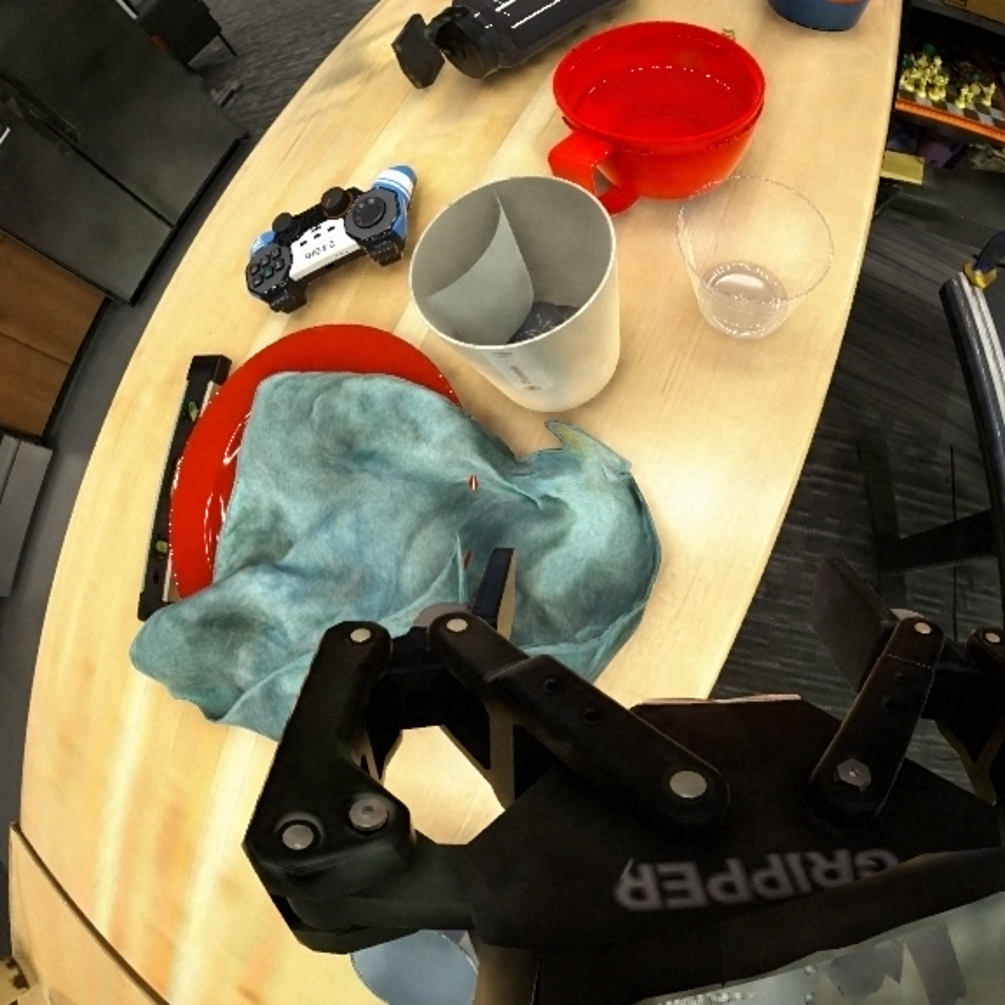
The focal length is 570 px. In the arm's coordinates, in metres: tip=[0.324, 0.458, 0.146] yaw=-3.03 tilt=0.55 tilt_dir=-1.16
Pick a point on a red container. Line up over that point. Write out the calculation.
Red container: pixel (658, 86)
Going straight down, the gripper lands at: (665, 578)
Error right in the image ≈ 0.007 m
Error up in the image ≈ 0.343 m
Image right, in the arm's axes = (cos(yaw), sin(yaw)) = (cos(-3.03), sin(-3.03)) = (-0.994, -0.111)
Image up, in the arm's axes = (-sin(yaw), cos(yaw)) = (0.111, -0.994)
Move = error right · image right + error up · image up = 0.007 · (-0.994, -0.111) + 0.343 · (0.111, -0.994) = (0.031, -0.342) m
Goal = tip + move = (0.324, 0.458) + (0.031, -0.342) = (0.355, 0.116) m
Length of the move = √(0.031² + (-0.342)²) = 0.343 m
Lined up to begin with (within 0.02 m)? 0.343 ≥ 0.02, so no
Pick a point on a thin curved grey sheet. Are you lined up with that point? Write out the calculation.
Thin curved grey sheet: pixel (473, 302)
Going straight down, the gripper lands at: (665, 578)
Error right in the image ≈ -0.091 m
Error up in the image ≈ 0.125 m
Image right, in the arm's axes = (cos(yaw), sin(yaw)) = (cos(-3.03), sin(-3.03)) = (-0.994, -0.111)
Image up, in the arm's axes = (-sin(yaw), cos(yaw)) = (0.111, -0.994)
Move = error right · image right + error up · image up = -0.091 · (-0.994, -0.111) + 0.125 · (0.111, -0.994) = (0.104, -0.114) m
Goal = tip + move = (0.324, 0.458) + (0.104, -0.114) = (0.428, 0.344) m
Length of the move = √(0.104² + (-0.114)²) = 0.154 m
Lined up (within 0.02 m)? 0.154 ≥ 0.02, so no
